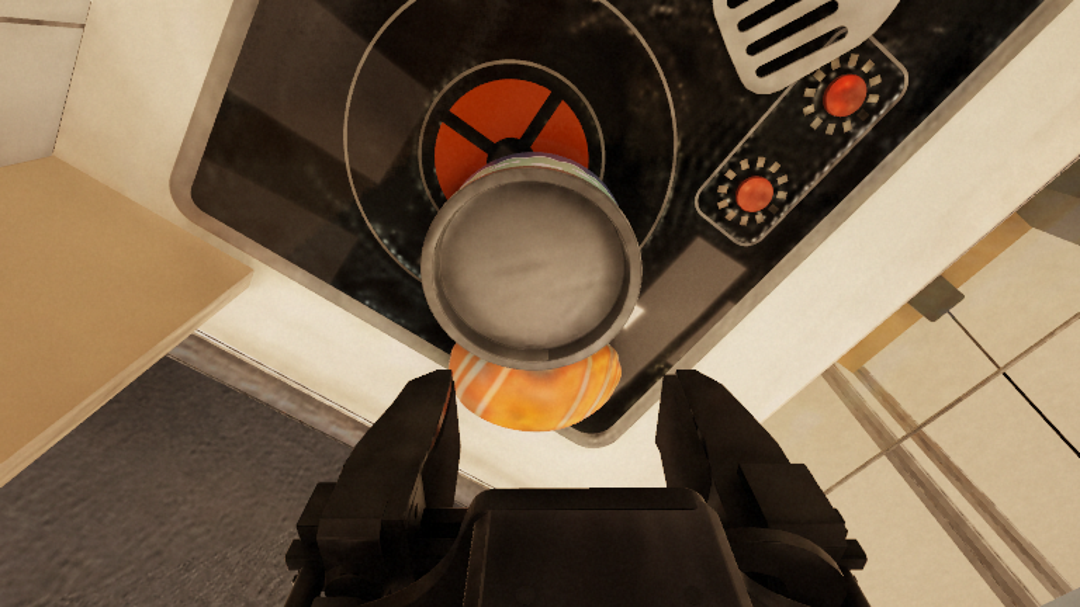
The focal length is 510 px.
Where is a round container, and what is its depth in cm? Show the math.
Location: (550, 257)
Opposite edges: (458, 191), (610, 342)
Span in pixels = sqrt((610 - 458)^2 + (342 - 191)^2) = 214 px
Physical span: about 6.5 cm
Distance = focal length * physical span / span in pixels = 510 * 6.5 / 214 = 15.5 cm
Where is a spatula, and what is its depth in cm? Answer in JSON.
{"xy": [850, 14], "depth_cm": 13.4}
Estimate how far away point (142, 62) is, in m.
0.159
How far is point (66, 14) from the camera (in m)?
0.148
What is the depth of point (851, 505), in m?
1.179
